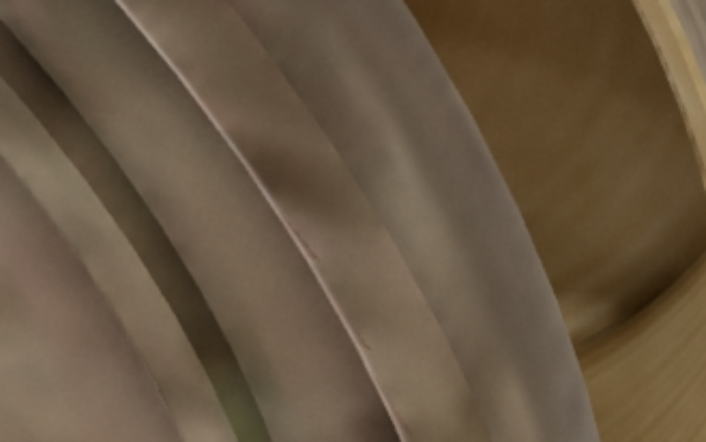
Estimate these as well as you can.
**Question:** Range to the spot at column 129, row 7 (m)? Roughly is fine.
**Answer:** 0.07

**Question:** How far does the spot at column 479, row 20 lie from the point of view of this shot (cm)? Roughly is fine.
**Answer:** 23

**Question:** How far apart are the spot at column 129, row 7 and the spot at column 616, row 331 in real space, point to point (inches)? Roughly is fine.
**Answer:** 7

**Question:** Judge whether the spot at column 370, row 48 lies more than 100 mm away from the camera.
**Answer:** No.

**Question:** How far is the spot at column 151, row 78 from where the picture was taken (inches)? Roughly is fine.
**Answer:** 3

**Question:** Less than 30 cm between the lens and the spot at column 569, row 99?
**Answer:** Yes.

